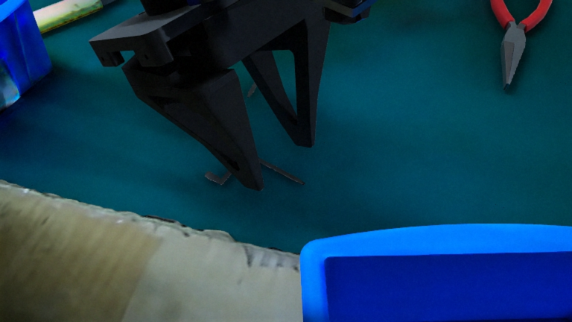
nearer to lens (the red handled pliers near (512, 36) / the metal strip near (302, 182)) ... metal strip
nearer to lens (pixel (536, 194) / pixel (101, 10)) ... pixel (536, 194)
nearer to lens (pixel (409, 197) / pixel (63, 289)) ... pixel (63, 289)
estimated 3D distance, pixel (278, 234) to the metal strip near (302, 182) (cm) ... 3.6
